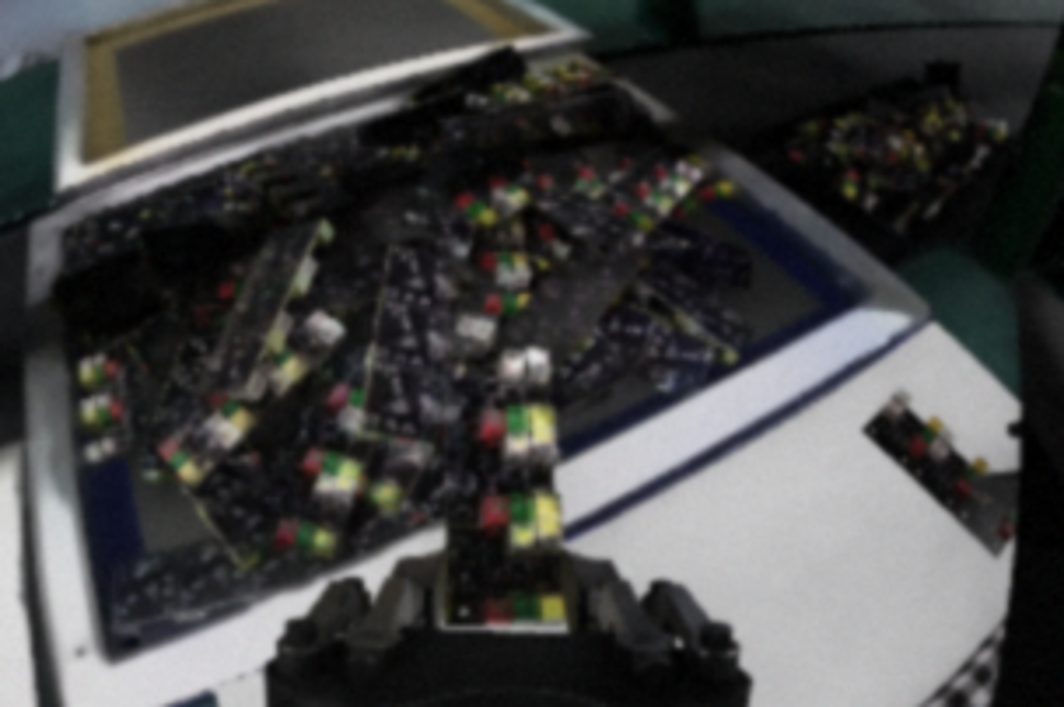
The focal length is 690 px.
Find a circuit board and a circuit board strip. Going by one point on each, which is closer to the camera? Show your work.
Circuit board: at (194, 425), depth ≈ 31.6 cm
Circuit board strip: at (491, 474), depth ≈ 24.4 cm
Depths: 24.4 < 31.6
Answer: circuit board strip
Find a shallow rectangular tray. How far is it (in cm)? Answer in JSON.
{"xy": [215, 71], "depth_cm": 63.9}
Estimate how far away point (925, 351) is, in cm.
37.2
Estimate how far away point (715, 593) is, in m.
0.28
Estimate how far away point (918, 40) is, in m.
0.79
